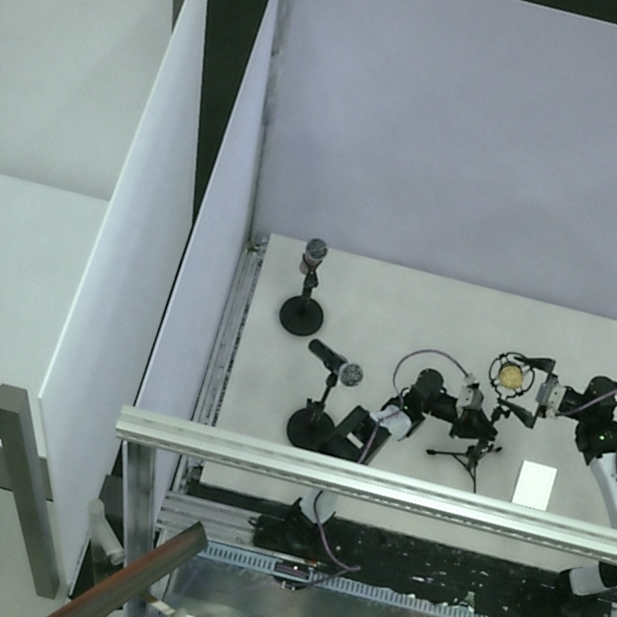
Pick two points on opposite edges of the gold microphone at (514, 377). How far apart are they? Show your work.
Real size: about 5.0 cm
Edge pixels: (499, 377), (523, 377)
Size in the image = 523 - 499 = 24 px
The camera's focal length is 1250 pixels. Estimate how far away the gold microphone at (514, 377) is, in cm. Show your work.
Depth = focal length * real size / size in the image = 1250 * 5.0 / 24 = 260.4 cm
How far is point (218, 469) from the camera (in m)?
2.868
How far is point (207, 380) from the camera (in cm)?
301.8
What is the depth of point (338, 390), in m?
3.005
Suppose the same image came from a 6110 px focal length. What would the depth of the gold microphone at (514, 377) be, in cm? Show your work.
Depth = focal length * real size / size in the image = 6110 * 5.0 / 24 = 1272.9 cm
